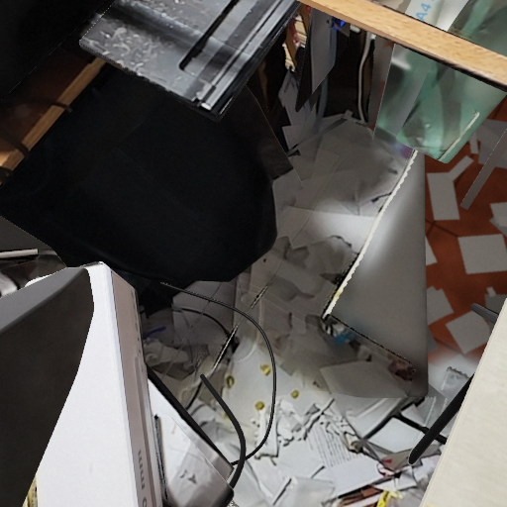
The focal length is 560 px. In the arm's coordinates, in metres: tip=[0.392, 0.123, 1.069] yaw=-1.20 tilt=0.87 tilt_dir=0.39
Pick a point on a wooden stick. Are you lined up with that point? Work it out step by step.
Wooden stick: at (482, 61)
Going straight down, the gripper lands at: (282, 473)
Gap right in the picture ≈ 0.121 m
Gap up in the picture ≈ 0.203 m
Picture right, in the arm's axes = (cos(yaw), sin(yaw)) = (cos(-1.20), sin(-1.20)) = (0.362, -0.932)
Picture up, in the arm's axes = (-sin(yaw), cos(yaw)) = (0.932, 0.362)
Move = gap right × picture right + gap up × picture up = 0.121 × (0.362, -0.932) + 0.203 × (0.932, 0.362) = (0.233, -0.039) m
Goal = tip + move = (0.392, 0.123) + (0.233, -0.039) = (0.625, 0.084) m
Length of the move = √(0.233² + (-0.039)²) = 0.236 m
Lined up (within 0.02 m)? 0.236 ≥ 0.02, so no
